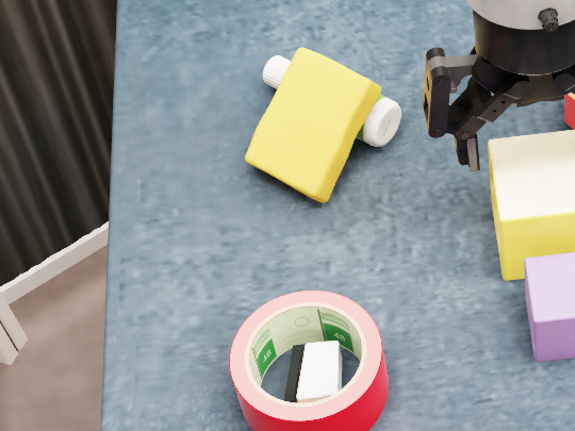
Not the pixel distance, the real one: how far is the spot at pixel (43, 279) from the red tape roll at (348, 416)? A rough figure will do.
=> About 101 centimeters
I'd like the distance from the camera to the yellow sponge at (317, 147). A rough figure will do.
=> About 113 centimeters
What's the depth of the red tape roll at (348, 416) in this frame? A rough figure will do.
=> About 100 centimeters
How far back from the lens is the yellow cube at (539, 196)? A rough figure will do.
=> About 103 centimeters
